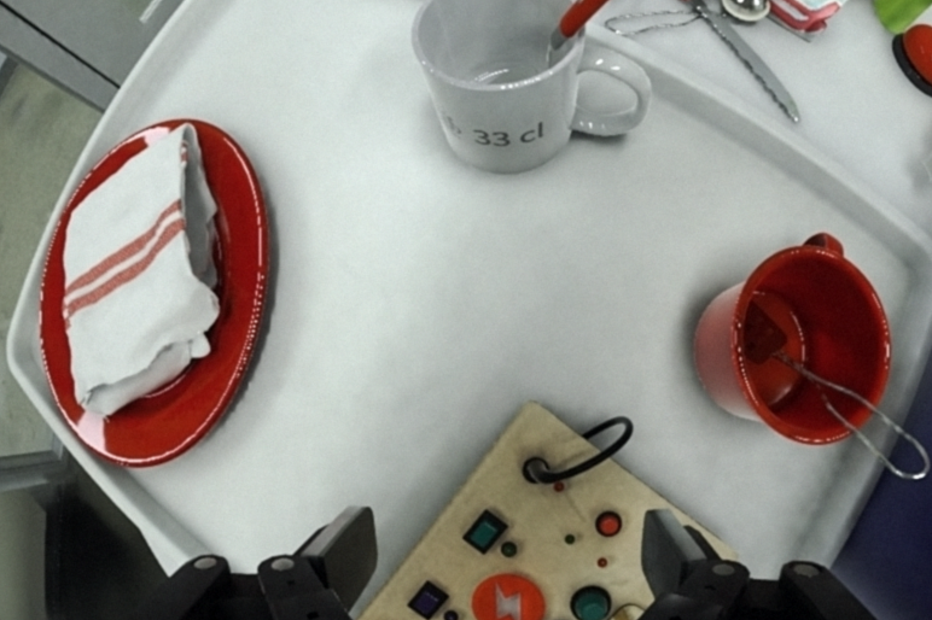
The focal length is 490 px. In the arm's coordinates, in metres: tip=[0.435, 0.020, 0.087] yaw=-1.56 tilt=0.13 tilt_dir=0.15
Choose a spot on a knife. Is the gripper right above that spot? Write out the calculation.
Knife: pixel (700, 6)
Where the gripper would land: (519, 469)
Offset right in the picture ≈ 0.132 m
Offset up in the picture ≈ 0.319 m
Picture right, in the arm's axes = (cos(yaw), sin(yaw)) = (cos(-1.56), sin(-1.56)) = (0.011, -1.000)
Picture up, in the arm's axes = (-sin(yaw), cos(yaw)) = (1.000, 0.011)
Move = offset right × picture right + offset up × picture up = 0.132 × (0.011, -1.000) + 0.319 × (1.000, 0.011) = (0.320, -0.128) m
Goal = tip + move = (0.435, 0.020) + (0.320, -0.128) = (0.755, -0.108) m
Distance to move = √(0.320² + (-0.128)²) = 0.345 m
Lined up (within 0.02 m)? 0.345 ≥ 0.02, so no
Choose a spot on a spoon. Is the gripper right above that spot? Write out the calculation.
Spoon: pixel (569, 24)
Where the gripper would land: (519, 469)
Offset right in the picture ≈ 0.024 m
Offset up in the picture ≈ 0.197 m
Picture right, in the arm's axes = (cos(yaw), sin(yaw)) = (cos(-1.56), sin(-1.56)) = (0.011, -1.000)
Picture up, in the arm's axes = (-sin(yaw), cos(yaw)) = (1.000, 0.011)
Move = offset right × picture right + offset up × picture up = 0.024 × (0.011, -1.000) + 0.197 × (1.000, 0.011) = (0.197, -0.022) m
Goal = tip + move = (0.435, 0.020) + (0.197, -0.022) = (0.632, -0.002) m
Distance to move = √(0.197² + (-0.022)²) = 0.198 m
Lined up (within 0.02 m)? 0.198 ≥ 0.02, so no
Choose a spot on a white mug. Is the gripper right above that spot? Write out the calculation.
White mug: pixel (495, 18)
Where the gripper would land: (519, 469)
Offset right in the picture ≈ -0.013 m
Offset up in the picture ≈ 0.244 m
Picture right, in the arm's axes = (cos(yaw), sin(yaw)) = (cos(-1.56), sin(-1.56)) = (0.011, -1.000)
Picture up, in the arm's axes = (-sin(yaw), cos(yaw)) = (1.000, 0.011)
Move = offset right × picture right + offset up × picture up = -0.013 × (0.011, -1.000) + 0.244 × (1.000, 0.011) = (0.244, 0.016) m
Goal = tip + move = (0.435, 0.020) + (0.244, 0.016) = (0.679, 0.036) m
Distance to move = √(0.244² + 0.016²) = 0.245 m
Lined up (within 0.02 m)? 0.245 ≥ 0.02, so no
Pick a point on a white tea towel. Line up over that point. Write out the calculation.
White tea towel: pixel (126, 293)
Where the gripper would land: (519, 469)
Offset right in the picture ≈ -0.255 m
Offset up in the picture ≈ 0.098 m
Picture right, in the arm's axes = (cos(yaw), sin(yaw)) = (cos(-1.56), sin(-1.56)) = (0.011, -1.000)
Picture up, in the arm's axes = (-sin(yaw), cos(yaw)) = (1.000, 0.011)
Move = offset right × picture right + offset up × picture up = -0.255 × (0.011, -1.000) + 0.098 × (1.000, 0.011) = (0.095, 0.256) m
Goal = tip + move = (0.435, 0.020) + (0.095, 0.256) = (0.530, 0.276) m
Distance to move = √(0.095² + 0.256²) = 0.273 m
Lined up already (within 0.02 m)? 0.273 ≥ 0.02, so no
